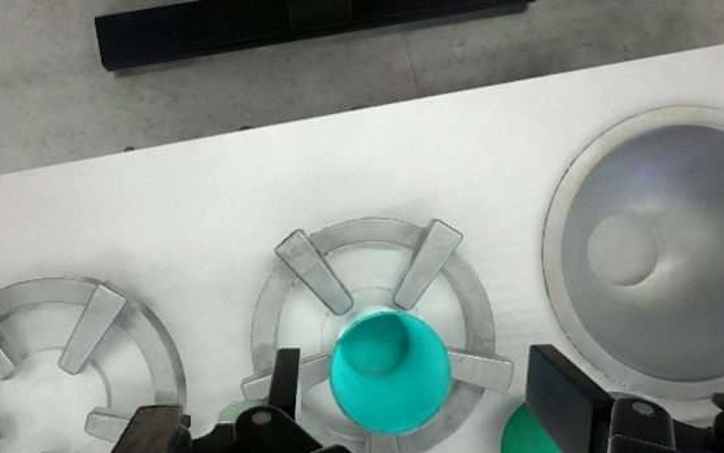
Please determine whether the point at <309, 366> is closer to the camera than the point at <410, 419>. Answer in JSON. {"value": false}
Camera distance of the teal cup at <409, 384> (centimetres)? Answer in JSON. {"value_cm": 24.0}
Looking at this photo, what's the depth of the gray sink bowl at <672, 221> (centimetres)? Answer in JSON. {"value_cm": 35.5}
From the camera, how far is the point at <598, 308> (centimetres)? Answer in JSON. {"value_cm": 34.5}
Tell which is farther away: the point at <341, 427> or the point at <671, 255>. Answer in JSON. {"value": "point at <671, 255>"}
What's the z-distance of the point at <519, 186> from the camera (centimetres)? Answer in JSON. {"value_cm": 29.1}
dist the point at <671, 255> to the gray sink bowl at <672, 221> (centimetres)? Answer in JSON. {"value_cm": 2.3}
